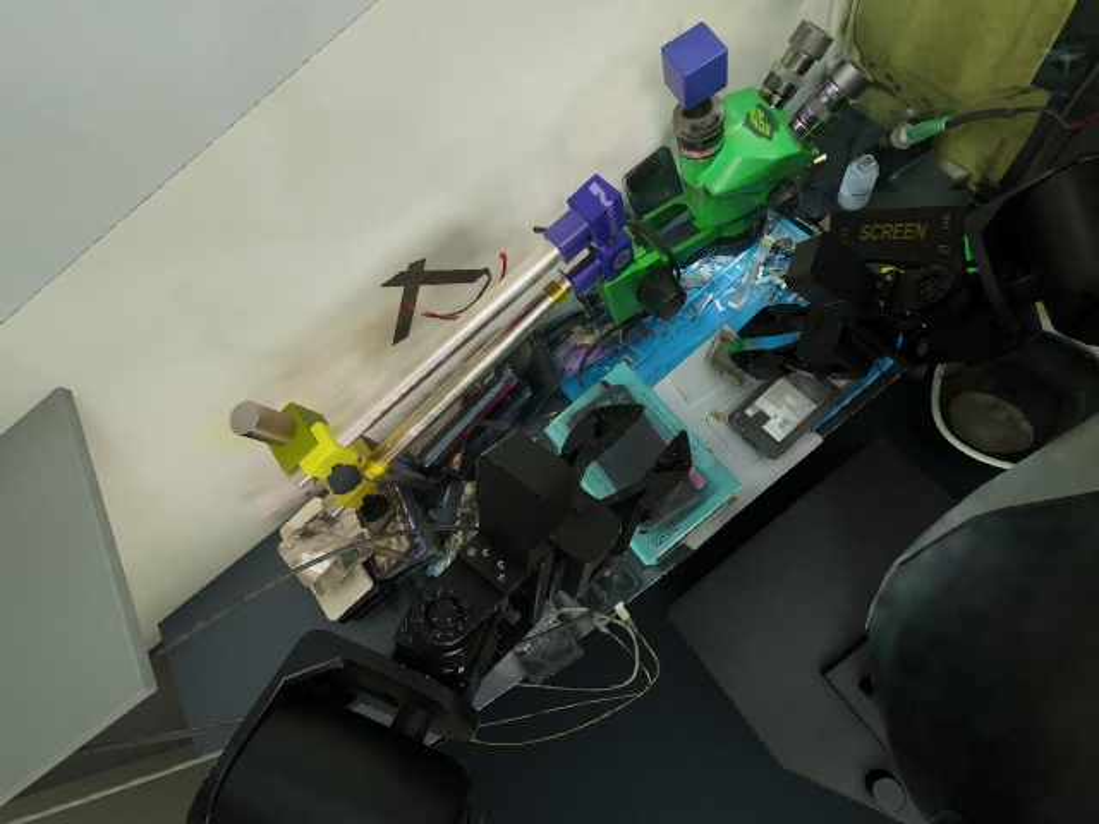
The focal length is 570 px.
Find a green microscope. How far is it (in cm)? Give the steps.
Pixel: (735, 162)
Opposite edges: (313, 480), (834, 40)
Apparent size = sqrt((834 - 313)**2 + (480 - 40)**2) = 682 px
Physical size ~ 65.4 cm
Depth = focal length * physical size / apparent size = 570 * 65.4 / 682 = 54.7 cm
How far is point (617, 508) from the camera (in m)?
0.426
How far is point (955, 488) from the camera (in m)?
1.324
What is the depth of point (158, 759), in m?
1.387
